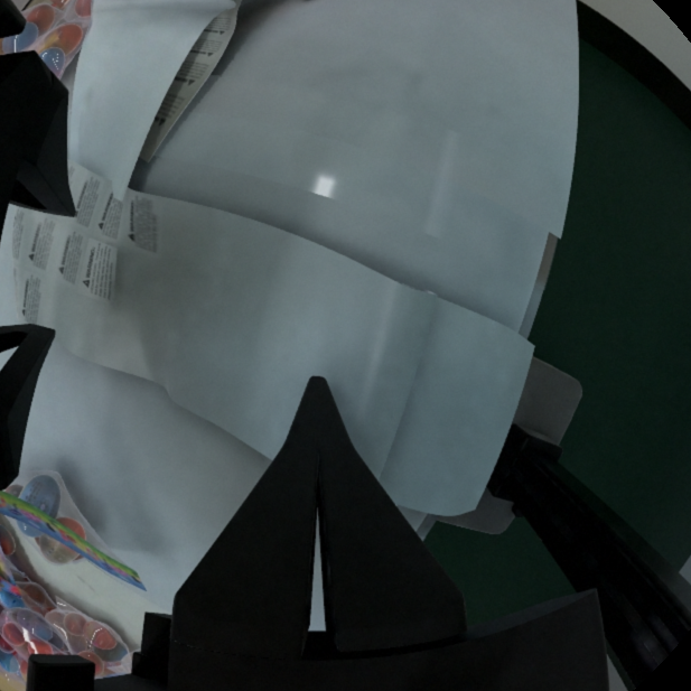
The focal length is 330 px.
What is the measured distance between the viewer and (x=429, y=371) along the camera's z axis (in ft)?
0.410

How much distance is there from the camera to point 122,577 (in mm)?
115

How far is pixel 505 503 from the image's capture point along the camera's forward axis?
0.715m

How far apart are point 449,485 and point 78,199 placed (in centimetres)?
22.3

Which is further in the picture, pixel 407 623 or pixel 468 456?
pixel 468 456

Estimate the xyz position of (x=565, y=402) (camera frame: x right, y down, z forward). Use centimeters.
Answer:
(54.3, 14.2, 67.8)

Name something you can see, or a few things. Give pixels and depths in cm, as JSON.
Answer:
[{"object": "small white warning label", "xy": [99, 255], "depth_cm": 12.0}]

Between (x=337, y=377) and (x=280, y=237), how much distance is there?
0.195ft

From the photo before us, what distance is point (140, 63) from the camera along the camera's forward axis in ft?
0.347

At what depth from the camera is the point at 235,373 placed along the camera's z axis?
128mm

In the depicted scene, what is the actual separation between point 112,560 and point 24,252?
178mm

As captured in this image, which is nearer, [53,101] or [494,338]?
[53,101]

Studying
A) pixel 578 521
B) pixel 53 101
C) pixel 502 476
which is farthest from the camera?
pixel 502 476

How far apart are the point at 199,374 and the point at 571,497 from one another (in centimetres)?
57.8

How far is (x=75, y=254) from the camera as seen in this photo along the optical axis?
120mm

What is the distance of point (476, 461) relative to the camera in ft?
0.421

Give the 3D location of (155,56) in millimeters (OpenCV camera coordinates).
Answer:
(-98, -156, 105)

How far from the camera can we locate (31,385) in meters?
0.063
